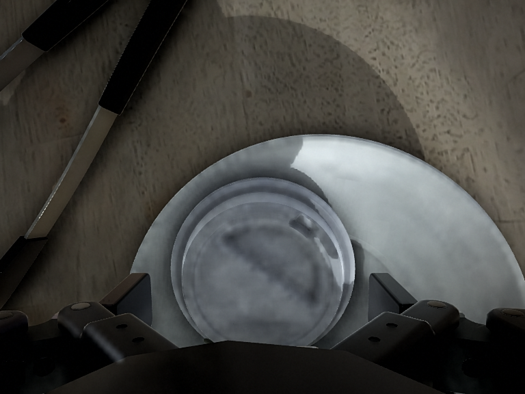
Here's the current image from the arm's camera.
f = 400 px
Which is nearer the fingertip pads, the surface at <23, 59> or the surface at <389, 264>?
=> surface at <389, 264>
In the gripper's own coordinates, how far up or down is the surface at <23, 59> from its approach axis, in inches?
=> up by 4.2
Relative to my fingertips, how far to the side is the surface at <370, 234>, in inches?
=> right by 2.0
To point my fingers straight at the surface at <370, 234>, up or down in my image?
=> up
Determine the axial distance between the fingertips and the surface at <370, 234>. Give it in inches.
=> 0.8
